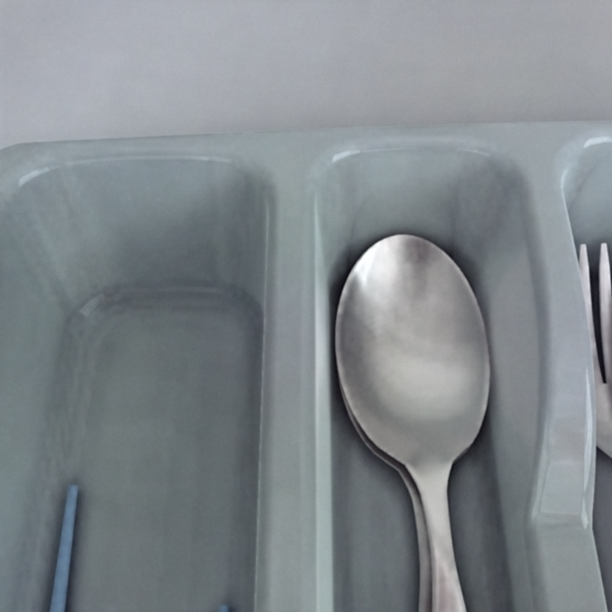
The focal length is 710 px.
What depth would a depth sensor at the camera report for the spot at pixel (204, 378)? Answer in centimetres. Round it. Its depth is about 22 centimeters.
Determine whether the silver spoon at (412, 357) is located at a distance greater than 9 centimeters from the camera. Yes
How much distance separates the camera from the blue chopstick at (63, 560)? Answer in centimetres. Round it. Approximately 19 centimeters.
